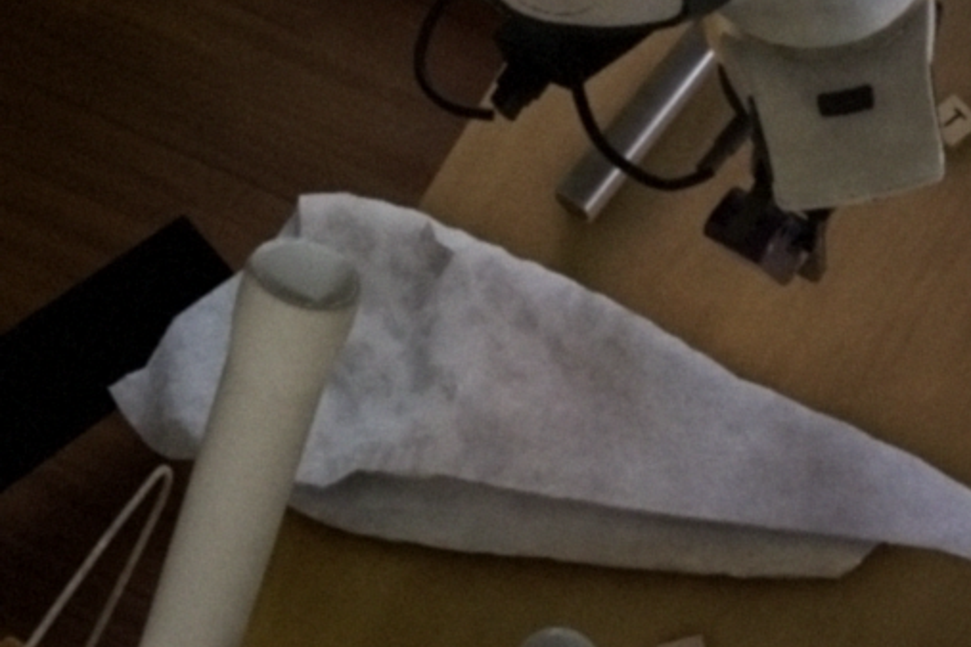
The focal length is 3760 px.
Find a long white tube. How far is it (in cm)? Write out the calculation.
Position in the image: (225, 571)
Edge pixels: (166, 556), (260, 584)
Size in pixels = √((260 - 166)² + (584 - 556)²) = 98 px
Actual size ≈ 1.5 cm
Depth = focal length × actual size / size in pixels = 3760 × 1.5 / 98 = 57.6 cm
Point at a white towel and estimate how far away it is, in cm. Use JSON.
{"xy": [609, 404], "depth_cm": 157.0}
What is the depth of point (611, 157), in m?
1.41
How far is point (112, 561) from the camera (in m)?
2.39
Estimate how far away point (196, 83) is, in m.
2.54
